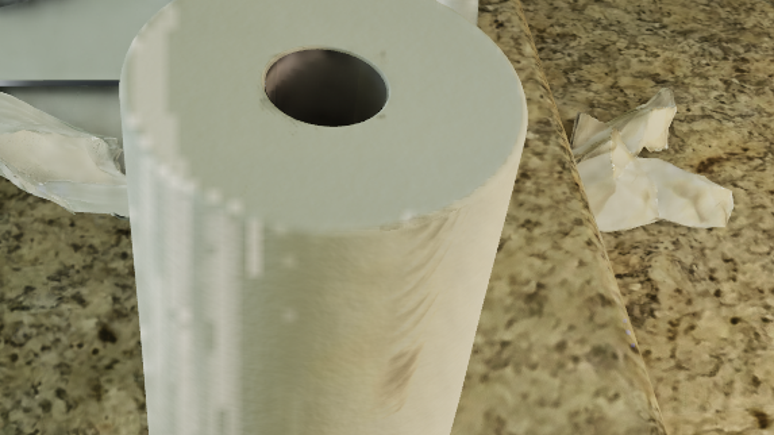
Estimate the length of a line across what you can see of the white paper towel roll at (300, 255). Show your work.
True span ~ 12.3 cm
Endpoints: (133, 255), (495, 255)
Span in pixels = 495 - 133 = 362 px
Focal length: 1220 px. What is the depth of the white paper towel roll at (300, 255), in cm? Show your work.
Distance from the camera = focal length * true span / span in pixels = 1220 * 12.3 / 362 = 41.5 cm
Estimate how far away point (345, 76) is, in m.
0.423
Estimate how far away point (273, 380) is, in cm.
41.7
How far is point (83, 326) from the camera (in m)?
0.670
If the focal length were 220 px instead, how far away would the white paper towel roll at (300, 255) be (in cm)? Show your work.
Distance from the camera = focal length * true span / span in pixels = 220 * 12.3 / 362 = 7.5 cm
